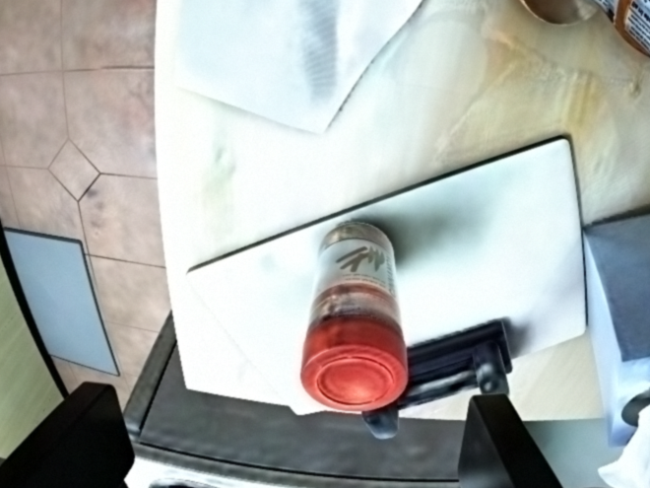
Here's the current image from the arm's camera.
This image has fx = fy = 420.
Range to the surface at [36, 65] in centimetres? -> 109.1
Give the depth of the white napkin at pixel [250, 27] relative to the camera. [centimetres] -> 21.6
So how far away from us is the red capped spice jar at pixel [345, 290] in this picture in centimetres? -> 21.8
